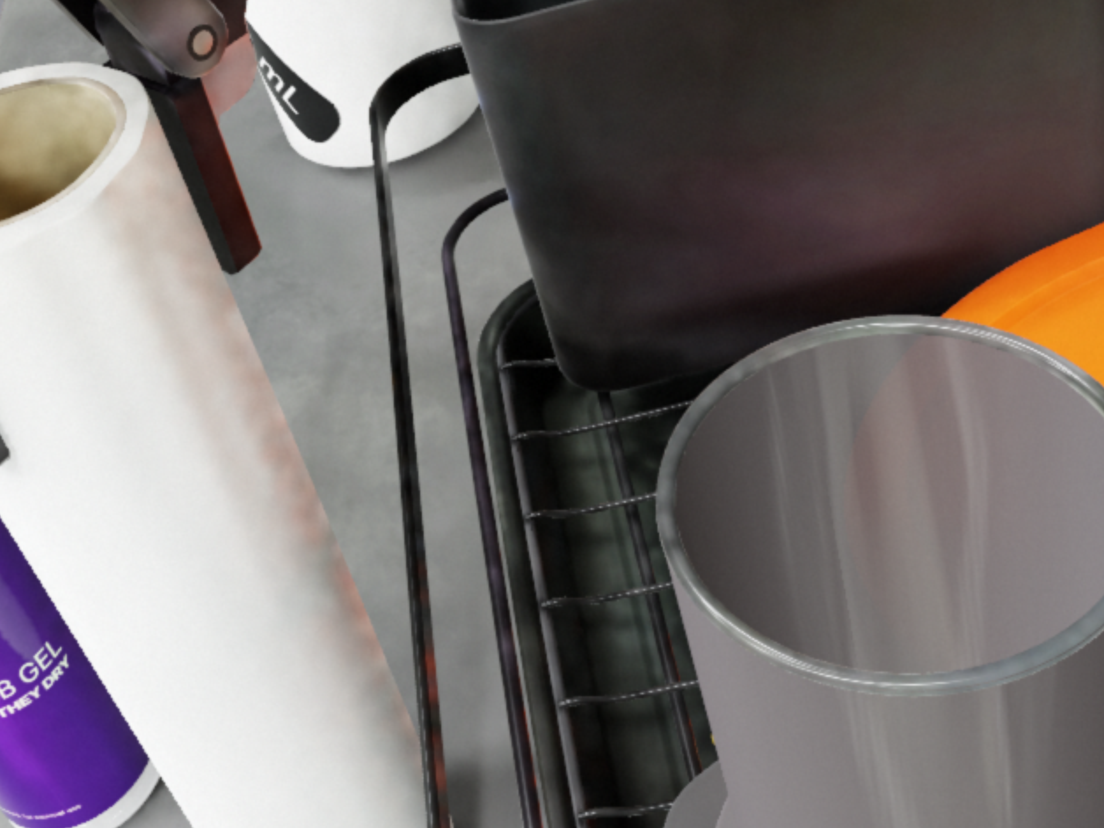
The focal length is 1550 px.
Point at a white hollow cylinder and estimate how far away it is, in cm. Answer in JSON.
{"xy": [18, 232], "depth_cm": 21.8}
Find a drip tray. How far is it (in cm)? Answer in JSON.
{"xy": [487, 370], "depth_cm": 42.4}
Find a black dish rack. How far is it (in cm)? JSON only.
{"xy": [431, 739], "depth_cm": 25.4}
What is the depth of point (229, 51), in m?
0.25
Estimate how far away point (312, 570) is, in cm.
28.2
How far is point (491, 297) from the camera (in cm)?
52.4
